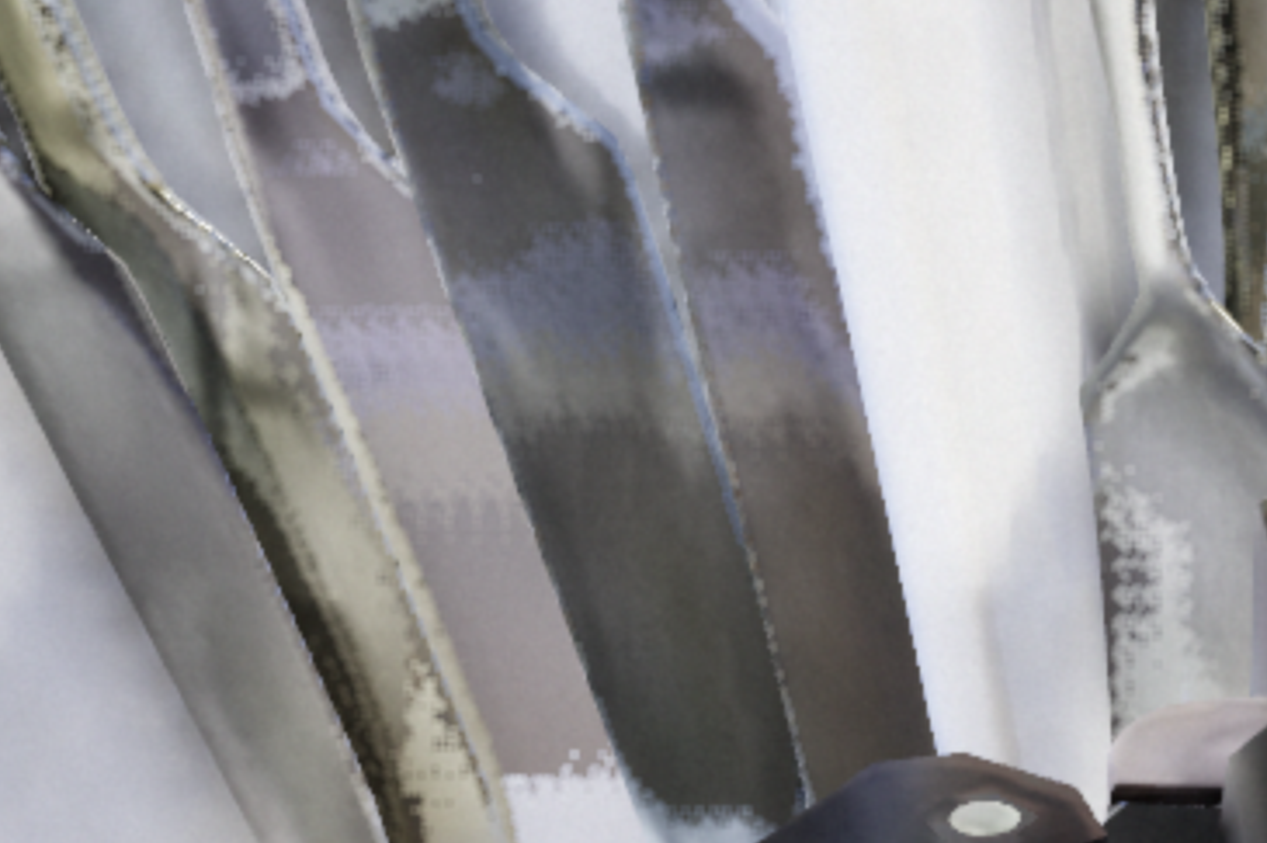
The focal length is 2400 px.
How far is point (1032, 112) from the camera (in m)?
0.181
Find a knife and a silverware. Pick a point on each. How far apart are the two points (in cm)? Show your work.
Knife: pixel (546, 175), depth ≈ 19.9 cm
Silverware: pixel (442, 497), depth ≈ 22.2 cm
Offset across the image ≈ 2.9 cm
Depth offset = 22.2 - 19.9 = 2.3 cm
Total distance = √(offset across the image² + depth offset²) = √(2.9² + 2.3²) = 3.7 cm
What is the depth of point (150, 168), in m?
0.199
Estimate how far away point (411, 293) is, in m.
0.207
